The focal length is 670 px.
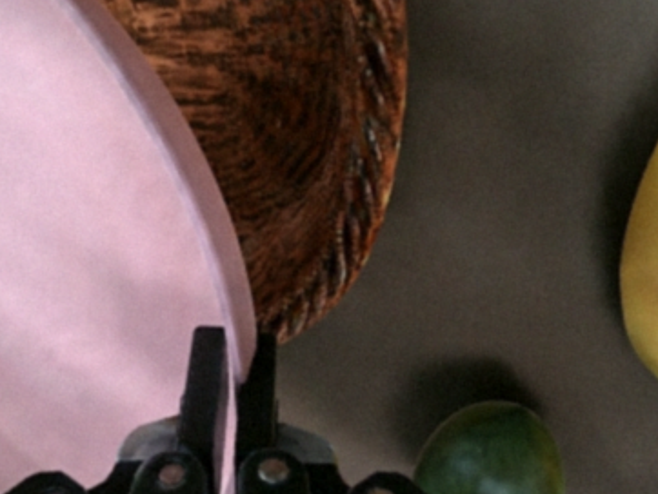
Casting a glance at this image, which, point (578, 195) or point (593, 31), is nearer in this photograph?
point (593, 31)

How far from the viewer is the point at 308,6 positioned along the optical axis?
236mm

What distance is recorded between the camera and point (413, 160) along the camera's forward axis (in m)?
0.26

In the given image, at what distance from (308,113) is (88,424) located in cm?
13.8

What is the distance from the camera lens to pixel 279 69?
248 mm

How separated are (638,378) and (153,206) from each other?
0.20m

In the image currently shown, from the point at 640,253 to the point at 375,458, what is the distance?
0.18 meters

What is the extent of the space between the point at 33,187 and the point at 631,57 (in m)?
0.19

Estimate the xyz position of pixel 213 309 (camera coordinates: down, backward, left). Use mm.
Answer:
(16, -168, 30)

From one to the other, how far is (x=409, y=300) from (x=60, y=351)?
146 mm

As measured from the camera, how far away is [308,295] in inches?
8.73

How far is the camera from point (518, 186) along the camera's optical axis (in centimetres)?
25.1

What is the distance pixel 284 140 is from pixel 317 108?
0.064 ft

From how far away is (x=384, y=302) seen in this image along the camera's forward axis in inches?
11.74

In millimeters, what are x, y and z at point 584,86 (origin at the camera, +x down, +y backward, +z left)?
(-52, -227, -83)

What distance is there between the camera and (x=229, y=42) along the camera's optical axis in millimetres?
250

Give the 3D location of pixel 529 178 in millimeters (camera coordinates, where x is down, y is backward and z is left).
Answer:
(-24, -248, -72)

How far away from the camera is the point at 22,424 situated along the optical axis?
240mm

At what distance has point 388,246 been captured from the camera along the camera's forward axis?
284 mm
